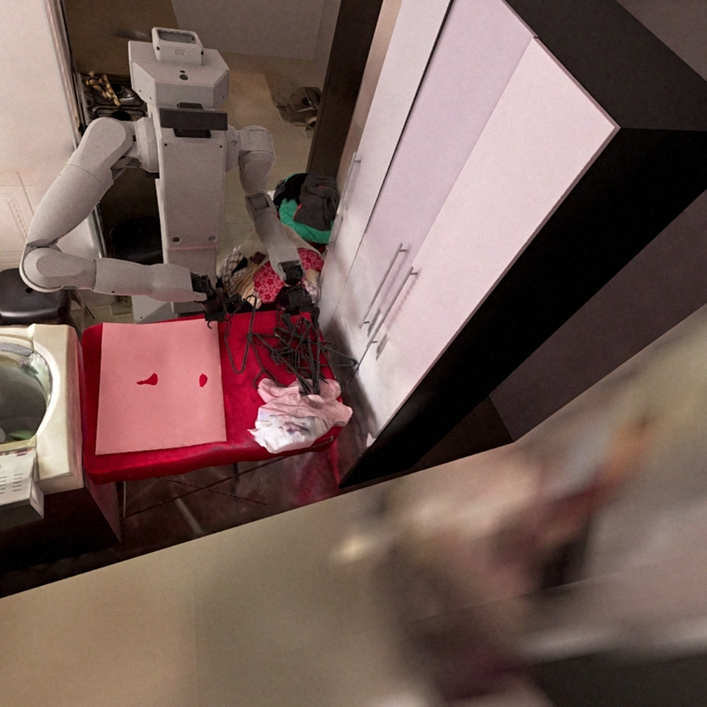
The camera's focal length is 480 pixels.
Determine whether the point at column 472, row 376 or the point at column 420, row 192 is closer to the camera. The point at column 420, row 192 sits closer.
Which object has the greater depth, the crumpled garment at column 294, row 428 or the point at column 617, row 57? I think the crumpled garment at column 294, row 428.
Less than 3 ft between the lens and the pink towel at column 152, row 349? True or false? false
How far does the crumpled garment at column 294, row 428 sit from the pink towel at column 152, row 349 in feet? I get 1.9 ft.
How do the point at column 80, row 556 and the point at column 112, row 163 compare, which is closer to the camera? The point at column 112, row 163 is closer.
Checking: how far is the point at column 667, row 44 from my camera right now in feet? That's 5.9 ft.
